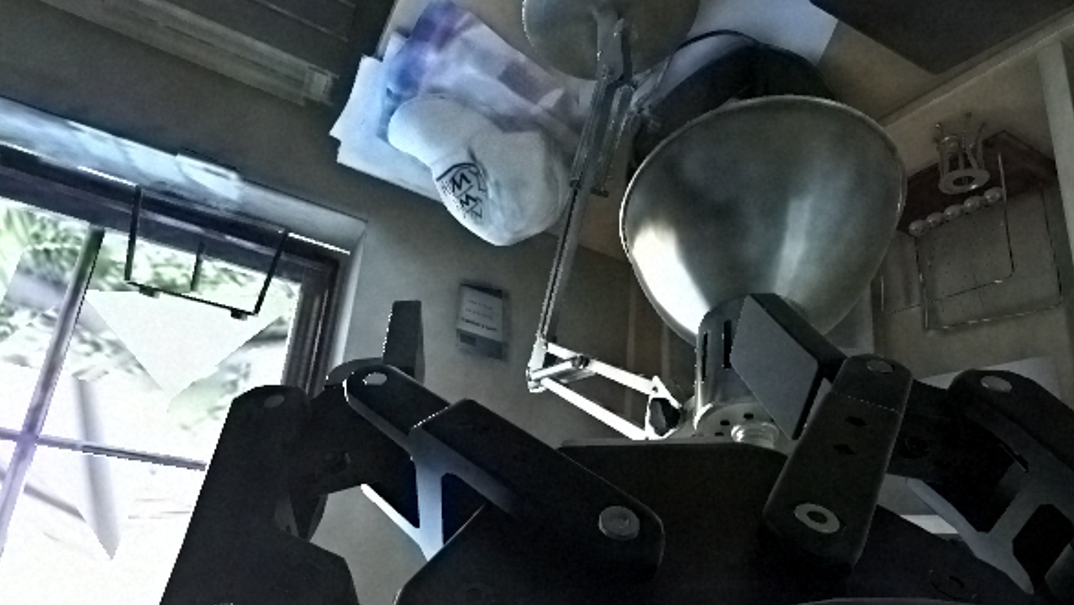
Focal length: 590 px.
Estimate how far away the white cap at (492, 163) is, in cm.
77.0
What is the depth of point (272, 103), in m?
1.027
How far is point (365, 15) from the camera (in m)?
1.143
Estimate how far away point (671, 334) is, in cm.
105.0
